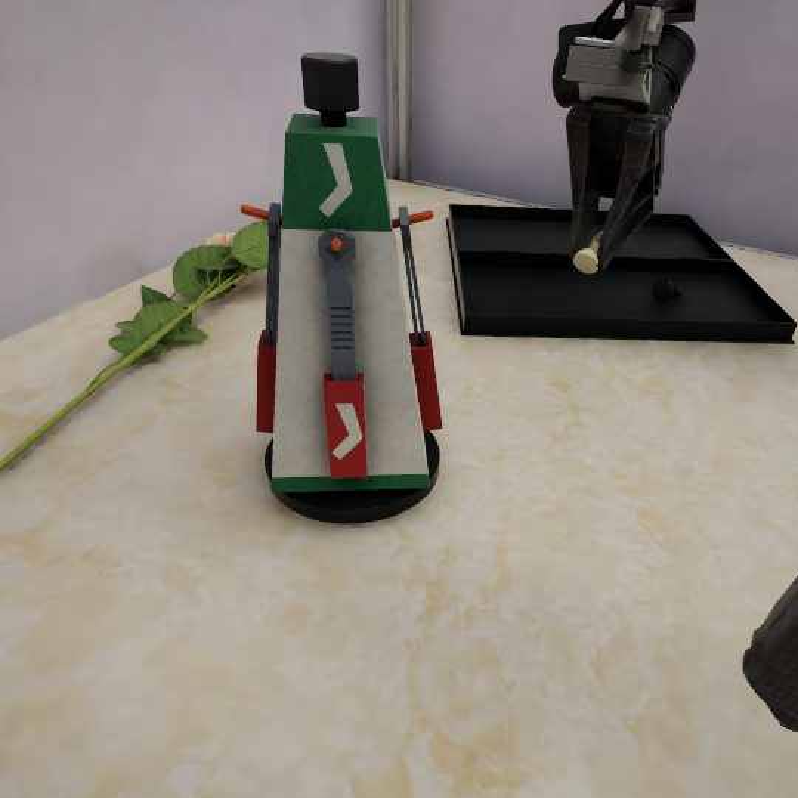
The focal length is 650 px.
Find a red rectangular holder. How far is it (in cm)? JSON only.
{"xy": [345, 463], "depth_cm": 36.0}
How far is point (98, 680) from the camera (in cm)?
30.1
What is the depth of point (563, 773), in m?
0.28
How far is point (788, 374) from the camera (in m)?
0.57
